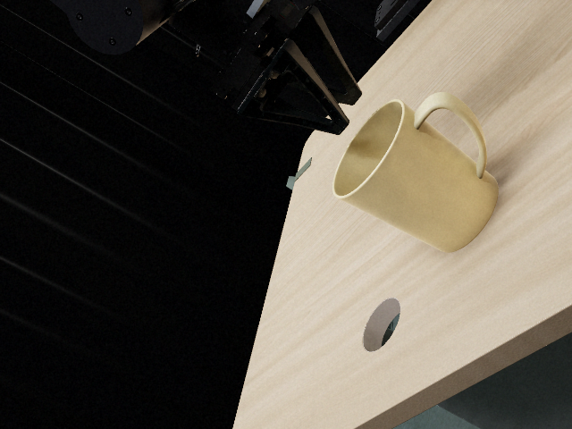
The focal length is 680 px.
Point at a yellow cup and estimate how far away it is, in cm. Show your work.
Pixel: (457, 189)
Edges: (359, 128), (497, 199)
Size in pixels = sqrt((497 - 359)^2 + (199 - 128)^2) = 155 px
Real size: about 12.2 cm
Distance = focal length * real size / size in pixels = 680 * 12.2 / 155 = 53.5 cm
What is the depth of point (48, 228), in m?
1.85
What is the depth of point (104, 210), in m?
2.02
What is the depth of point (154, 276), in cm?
198.5
